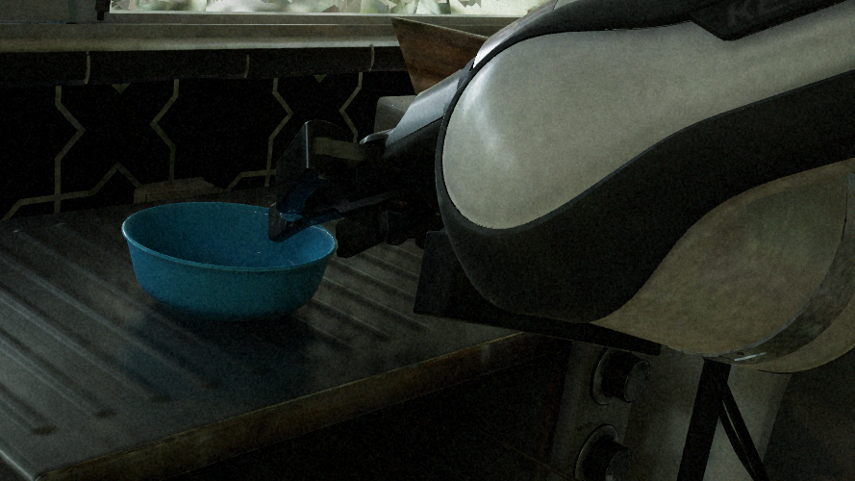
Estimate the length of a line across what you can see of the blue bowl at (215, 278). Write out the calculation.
Real span ≈ 10.2 cm
Edges: (132, 262), (328, 262)
Span in pixels = 328 - 132 = 196 px
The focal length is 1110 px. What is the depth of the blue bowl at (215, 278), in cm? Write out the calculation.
Distance = focal length * real span / span in pixels = 1110 * 10.2 / 196 = 57.8 cm
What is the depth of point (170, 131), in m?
0.95
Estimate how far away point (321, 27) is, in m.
1.11
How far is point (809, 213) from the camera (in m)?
0.35
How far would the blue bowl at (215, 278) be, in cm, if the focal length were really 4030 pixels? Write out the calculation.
Distance = focal length * real span / span in pixels = 4030 * 10.2 / 196 = 209.7 cm
